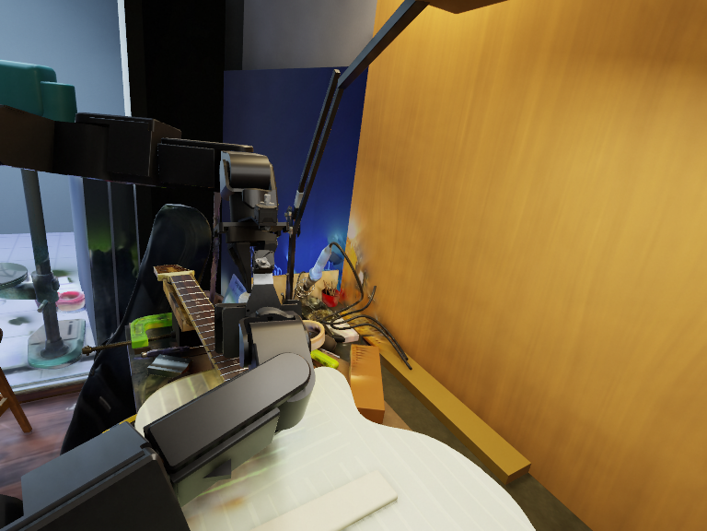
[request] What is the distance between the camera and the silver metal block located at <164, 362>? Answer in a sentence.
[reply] From the viewpoint of this photo, the silver metal block located at <164, 362> is 75 centimetres away.
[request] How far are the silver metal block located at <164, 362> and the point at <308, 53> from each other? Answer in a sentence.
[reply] Going straight from the silver metal block located at <164, 362> to the point at <308, 53> covers 100 centimetres.
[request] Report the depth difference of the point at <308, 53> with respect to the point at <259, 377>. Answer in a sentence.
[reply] Behind the point at <259, 377>, at a greater camera distance, sits the point at <308, 53>, by 87 centimetres.
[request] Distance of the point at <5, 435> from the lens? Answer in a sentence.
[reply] The point at <5, 435> appears at a camera distance of 163 centimetres.
